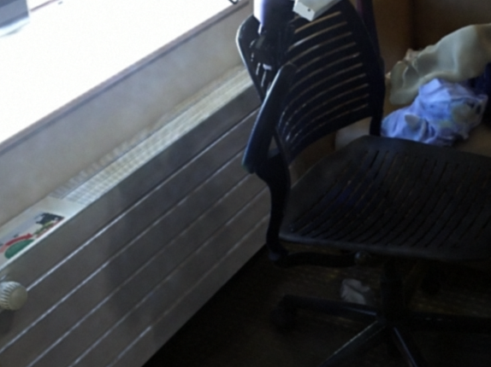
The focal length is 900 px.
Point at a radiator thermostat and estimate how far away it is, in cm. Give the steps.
Position in the image: (9, 301)
Edge pixels: (6, 308), (15, 282)
Size in the image = sqrt((15 - 6)**2 + (308 - 282)**2) = 28 px
Actual size ~ 4.9 cm
Depth = focal length * actual size / size in the image = 900 * 4.9 / 28 = 157.5 cm
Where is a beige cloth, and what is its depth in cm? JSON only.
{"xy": [448, 56], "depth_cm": 224.6}
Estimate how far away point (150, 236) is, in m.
2.00
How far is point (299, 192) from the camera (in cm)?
200.8
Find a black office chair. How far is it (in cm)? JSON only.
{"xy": [381, 245], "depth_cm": 175.9}
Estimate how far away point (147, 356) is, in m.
2.05
